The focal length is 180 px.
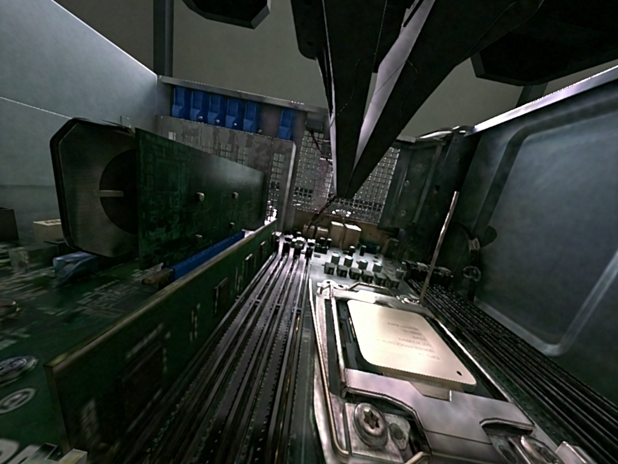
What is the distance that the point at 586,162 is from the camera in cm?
10.2

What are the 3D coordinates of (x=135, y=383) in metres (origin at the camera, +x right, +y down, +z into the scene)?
(-0.034, 0.030, 0.036)

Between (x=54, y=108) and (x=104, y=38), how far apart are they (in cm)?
7.3

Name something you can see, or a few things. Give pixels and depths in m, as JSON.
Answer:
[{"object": "graphics card", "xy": [146, 212], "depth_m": 0.072}]

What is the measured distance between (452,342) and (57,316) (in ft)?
0.537

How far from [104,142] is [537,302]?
0.772 ft

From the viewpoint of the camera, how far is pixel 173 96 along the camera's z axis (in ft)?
0.695

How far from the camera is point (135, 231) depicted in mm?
85

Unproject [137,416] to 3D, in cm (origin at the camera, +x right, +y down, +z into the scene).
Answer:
(-3.7, 4.0, 3.9)

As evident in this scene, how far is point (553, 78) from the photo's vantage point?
8.9 centimetres

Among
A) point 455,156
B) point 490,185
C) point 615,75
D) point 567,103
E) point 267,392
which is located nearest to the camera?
point 267,392

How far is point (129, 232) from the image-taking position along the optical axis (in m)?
0.083

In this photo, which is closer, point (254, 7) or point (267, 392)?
point (267, 392)

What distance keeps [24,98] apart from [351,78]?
0.204 m

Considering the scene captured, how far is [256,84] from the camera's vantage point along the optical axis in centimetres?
154.7

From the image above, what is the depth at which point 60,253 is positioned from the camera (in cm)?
9.3

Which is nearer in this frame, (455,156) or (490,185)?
(490,185)

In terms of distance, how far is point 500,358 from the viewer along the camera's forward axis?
8.2 cm
